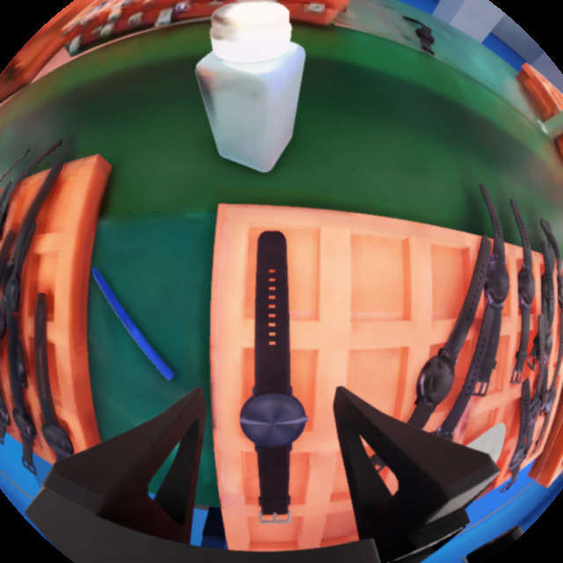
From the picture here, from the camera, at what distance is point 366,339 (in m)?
0.158

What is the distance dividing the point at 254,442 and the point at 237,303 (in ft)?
0.321

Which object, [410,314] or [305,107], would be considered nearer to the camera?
[410,314]

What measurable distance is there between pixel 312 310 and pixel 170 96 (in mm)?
279

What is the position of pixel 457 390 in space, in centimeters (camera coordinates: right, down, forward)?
(16.7, 10.3, 16.9)

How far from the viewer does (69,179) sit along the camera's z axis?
16.7cm

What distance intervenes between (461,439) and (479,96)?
21.26 inches

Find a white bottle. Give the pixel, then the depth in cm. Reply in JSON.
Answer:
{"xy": [257, 123], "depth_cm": 13.0}

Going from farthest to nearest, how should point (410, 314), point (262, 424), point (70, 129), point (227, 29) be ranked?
1. point (70, 129)
2. point (410, 314)
3. point (262, 424)
4. point (227, 29)

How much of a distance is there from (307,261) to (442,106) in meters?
0.316

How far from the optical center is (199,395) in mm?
91

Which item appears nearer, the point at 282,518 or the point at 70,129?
the point at 282,518

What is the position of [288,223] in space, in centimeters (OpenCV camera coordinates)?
(0.5, -4.0, 16.2)

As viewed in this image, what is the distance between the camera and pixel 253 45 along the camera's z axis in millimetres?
77

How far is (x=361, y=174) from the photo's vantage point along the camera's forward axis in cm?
20.1

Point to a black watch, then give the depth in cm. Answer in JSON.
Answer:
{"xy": [274, 439], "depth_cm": 13.9}

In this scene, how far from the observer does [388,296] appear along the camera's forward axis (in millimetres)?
174

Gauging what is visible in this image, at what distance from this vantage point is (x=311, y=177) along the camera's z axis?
19.7 cm

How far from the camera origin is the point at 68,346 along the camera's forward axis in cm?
14.5
